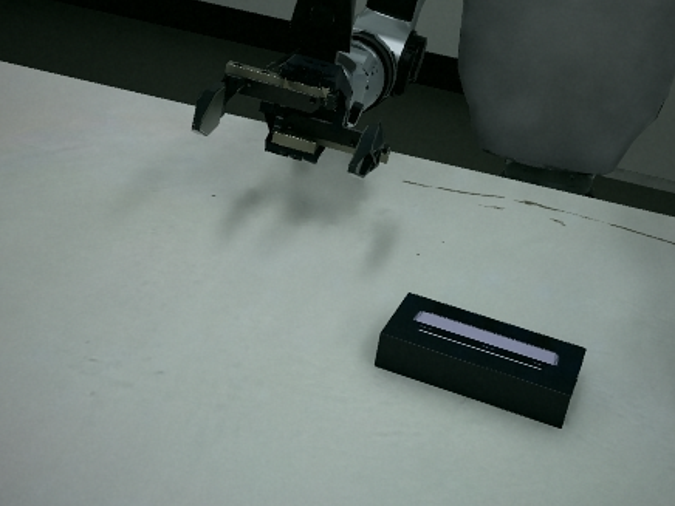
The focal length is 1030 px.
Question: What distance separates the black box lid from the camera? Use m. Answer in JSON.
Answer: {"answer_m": 0.572}

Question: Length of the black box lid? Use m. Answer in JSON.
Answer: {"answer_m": 0.110}

